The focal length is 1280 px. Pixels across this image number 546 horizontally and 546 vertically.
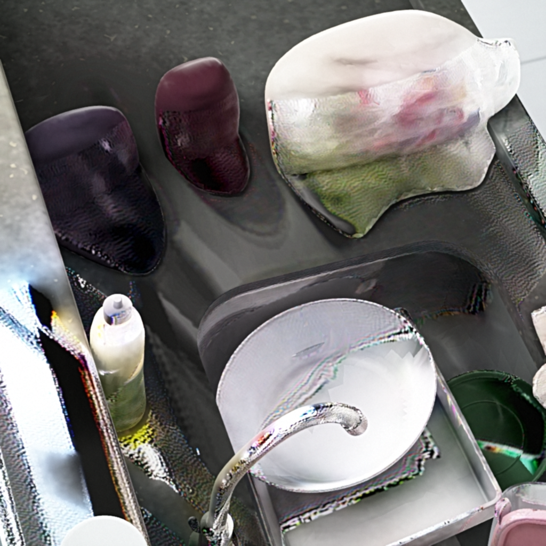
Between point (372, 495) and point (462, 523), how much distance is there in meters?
0.103

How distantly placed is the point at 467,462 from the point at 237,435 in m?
0.225

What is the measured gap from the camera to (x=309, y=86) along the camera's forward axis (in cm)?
129.7

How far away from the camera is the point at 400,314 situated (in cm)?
132.3

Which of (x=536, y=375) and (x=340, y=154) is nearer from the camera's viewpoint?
(x=536, y=375)

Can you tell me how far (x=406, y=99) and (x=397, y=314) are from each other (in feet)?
0.736

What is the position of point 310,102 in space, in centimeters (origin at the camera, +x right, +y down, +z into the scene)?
(3.8, -17.4, 130.5)

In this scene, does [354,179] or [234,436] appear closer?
[234,436]

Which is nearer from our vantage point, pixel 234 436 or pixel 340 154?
pixel 234 436

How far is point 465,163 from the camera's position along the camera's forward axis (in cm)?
137.7

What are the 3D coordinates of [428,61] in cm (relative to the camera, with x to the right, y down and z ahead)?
(16.0, -21.8, 131.8)

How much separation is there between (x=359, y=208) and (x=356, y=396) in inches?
7.71

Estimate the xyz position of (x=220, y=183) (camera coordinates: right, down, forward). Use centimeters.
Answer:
(-5.5, -9.4, 133.6)

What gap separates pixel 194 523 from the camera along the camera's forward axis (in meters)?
1.076

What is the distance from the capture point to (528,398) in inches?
49.84

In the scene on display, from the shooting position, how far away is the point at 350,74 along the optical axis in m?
1.300

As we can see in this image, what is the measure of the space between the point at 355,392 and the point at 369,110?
288 mm

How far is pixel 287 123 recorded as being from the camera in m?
1.318

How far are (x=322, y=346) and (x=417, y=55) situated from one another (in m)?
0.315

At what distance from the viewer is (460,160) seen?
1.377m

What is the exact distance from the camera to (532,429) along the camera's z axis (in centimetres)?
125.0
